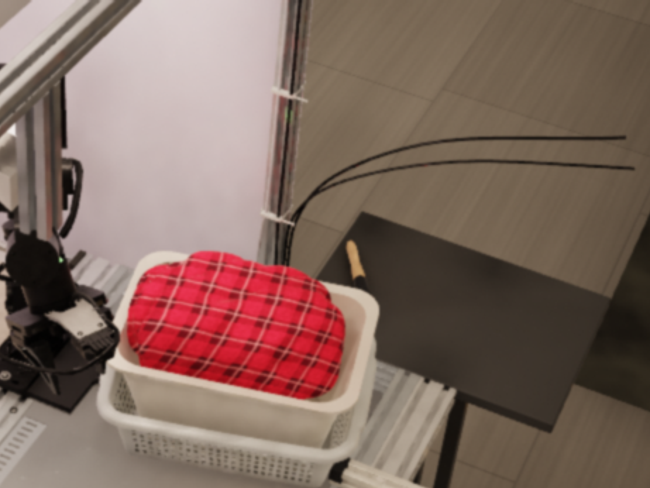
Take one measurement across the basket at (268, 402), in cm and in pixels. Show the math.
Real span ~ 27.8 cm
Edge pixels: (220, 470), (258, 263)
Span in pixels = sqrt((258 - 220)**2 + (470 - 263)**2) = 210 px
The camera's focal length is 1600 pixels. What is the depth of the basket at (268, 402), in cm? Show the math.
Depth = focal length * real span / span in pixels = 1600 * 27.8 / 210 = 211.8 cm
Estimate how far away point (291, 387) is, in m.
2.017
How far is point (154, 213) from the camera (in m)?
2.312
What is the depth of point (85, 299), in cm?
180.3
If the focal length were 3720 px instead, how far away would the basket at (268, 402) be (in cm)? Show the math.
Depth = focal length * real span / span in pixels = 3720 * 27.8 / 210 = 492.5 cm
